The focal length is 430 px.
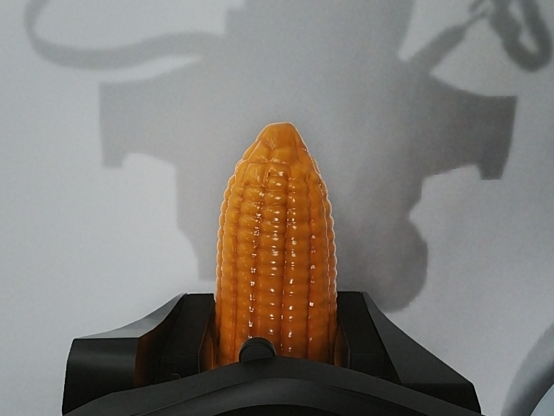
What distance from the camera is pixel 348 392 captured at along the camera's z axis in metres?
0.078

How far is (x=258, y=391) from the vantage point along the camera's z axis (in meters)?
0.077

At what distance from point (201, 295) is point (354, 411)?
0.096 m

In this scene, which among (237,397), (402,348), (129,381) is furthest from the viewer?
(402,348)

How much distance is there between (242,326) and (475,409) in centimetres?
6.9

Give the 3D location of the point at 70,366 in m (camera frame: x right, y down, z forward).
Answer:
(-0.048, 0.037, 0.100)

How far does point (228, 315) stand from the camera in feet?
0.466

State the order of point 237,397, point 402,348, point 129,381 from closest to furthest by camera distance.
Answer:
point 237,397 < point 129,381 < point 402,348

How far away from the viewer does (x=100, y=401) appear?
8.5 cm

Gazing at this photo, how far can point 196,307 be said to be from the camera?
155 millimetres

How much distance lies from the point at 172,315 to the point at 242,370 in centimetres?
6.6

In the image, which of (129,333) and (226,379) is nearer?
(226,379)

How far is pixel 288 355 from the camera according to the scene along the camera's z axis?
5.38 inches

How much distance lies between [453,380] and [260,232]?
6.5 cm

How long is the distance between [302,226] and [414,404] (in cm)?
6.1

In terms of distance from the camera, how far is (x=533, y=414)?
192 mm

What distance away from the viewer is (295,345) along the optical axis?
0.447 feet

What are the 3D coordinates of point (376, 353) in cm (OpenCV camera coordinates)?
(2.9, 4.3, 12.6)

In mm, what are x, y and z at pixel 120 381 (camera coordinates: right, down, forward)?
(-36, 40, 99)

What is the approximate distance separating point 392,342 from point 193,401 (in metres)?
0.071

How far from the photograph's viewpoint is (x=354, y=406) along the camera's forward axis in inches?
3.09

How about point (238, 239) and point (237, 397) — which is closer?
point (237, 397)

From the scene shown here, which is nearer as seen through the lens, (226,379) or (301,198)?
(226,379)
